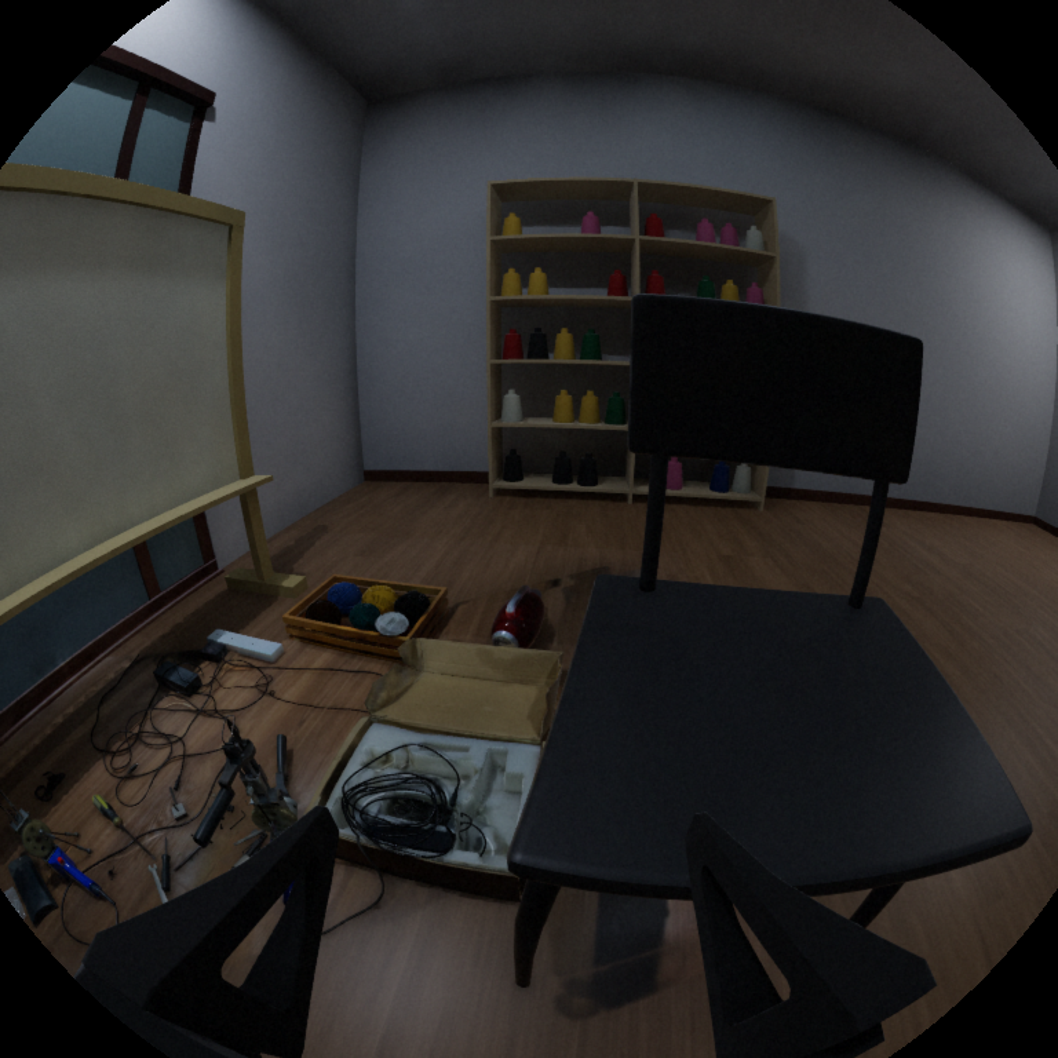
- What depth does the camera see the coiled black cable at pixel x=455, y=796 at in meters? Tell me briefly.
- The coiled black cable at pixel x=455, y=796 sits about 0.638 m away.
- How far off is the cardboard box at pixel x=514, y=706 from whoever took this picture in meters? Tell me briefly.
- Approximately 0.908 m.
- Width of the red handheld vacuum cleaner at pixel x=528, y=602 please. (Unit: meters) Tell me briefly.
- Approximately 0.119 m.
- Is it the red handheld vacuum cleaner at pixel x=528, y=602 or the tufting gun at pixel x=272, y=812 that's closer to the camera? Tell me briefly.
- Looks like the tufting gun.
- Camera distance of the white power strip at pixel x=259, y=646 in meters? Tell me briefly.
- It's about 1.088 m away.
